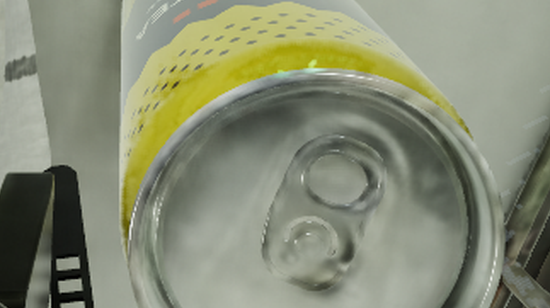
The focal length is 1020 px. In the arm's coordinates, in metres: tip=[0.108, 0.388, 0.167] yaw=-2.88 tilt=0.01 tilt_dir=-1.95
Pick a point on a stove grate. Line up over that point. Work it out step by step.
Stove grate: at (544, 300)
Spot straight below the gripper: (238, 28)
Error right in the picture ≈ 0.087 m
Error up in the picture ≈ -0.068 m
Picture right, in the arm's axes = (cos(yaw), sin(yaw)) = (cos(-2.88), sin(-2.88)) = (-0.966, -0.259)
Picture up, in the arm's axes = (-sin(yaw), cos(yaw)) = (0.259, -0.966)
Move = error right × picture right + error up × picture up = 0.087 × (-0.966, -0.259) + (-0.068) × (0.259, -0.966) = (-0.102, 0.043) m
New position = tip + move = (0.108, 0.388) + (-0.102, 0.043) = (0.006, 0.431) m
Distance to move = √((-0.102)² + 0.043²) = 0.111 m
Lined up before moving (within 0.02 m)? 0.111 ≥ 0.02, so no
